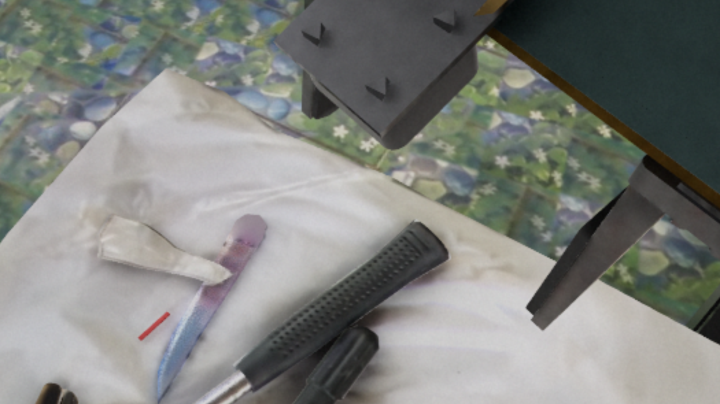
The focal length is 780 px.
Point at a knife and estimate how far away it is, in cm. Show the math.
Position in the image: (207, 296)
Endpoints: (157, 391), (257, 215)
Span in the image = sqrt((257 - 157)^2 + (391 - 215)^2) = 202 px
Actual span: about 11.6 cm
Distance from the camera = focal length * actual span / span in the image = 780 * 11.6 / 202 = 44.8 cm
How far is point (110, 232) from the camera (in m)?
0.453
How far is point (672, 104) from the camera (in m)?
0.121
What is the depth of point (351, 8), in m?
0.136
